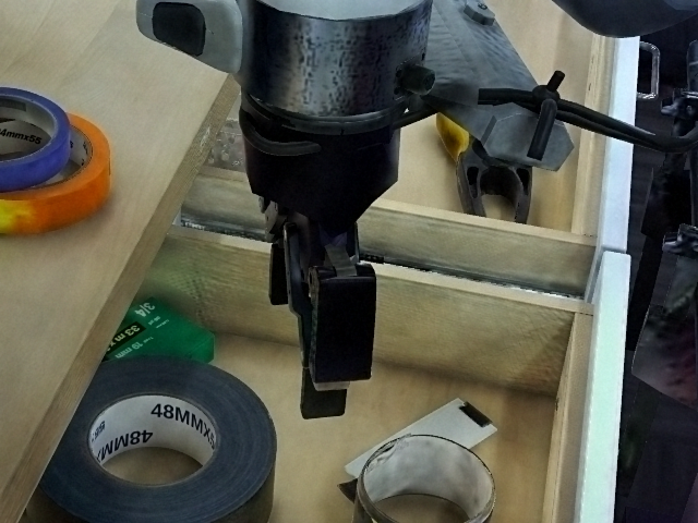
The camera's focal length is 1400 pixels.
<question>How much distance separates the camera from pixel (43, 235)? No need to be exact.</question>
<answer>0.83 m.</answer>
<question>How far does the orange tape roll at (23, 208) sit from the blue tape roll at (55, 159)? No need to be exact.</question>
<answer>0.04 m.</answer>
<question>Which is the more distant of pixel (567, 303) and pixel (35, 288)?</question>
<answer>Pixel (567, 303).</answer>
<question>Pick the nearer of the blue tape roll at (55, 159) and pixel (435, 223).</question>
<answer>The blue tape roll at (55, 159).</answer>
